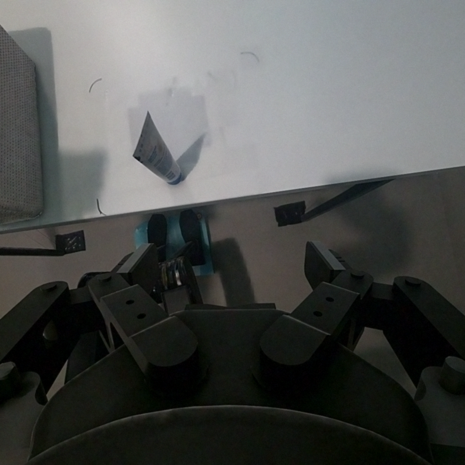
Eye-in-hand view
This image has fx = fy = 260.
Prompt: Is the tool tip left of the point at x=192, y=101? Answer in JSON.
Response: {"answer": false}

Prompt: How far is the point at x=192, y=101 from the tool's pointing line, up or down, in the wrist camera image, in cm? Answer in JSON. Use signs: + is down.
Response: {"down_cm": -13.4}

Prompt: Relative to where the hand is now, is the point at x=189, y=116 left or right? Answer in JSON.
Response: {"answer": "left"}

Prompt: Looking at the gripper, is the point at x=278, y=158 off to its left or its right? Answer in JSON.
Response: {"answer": "right"}

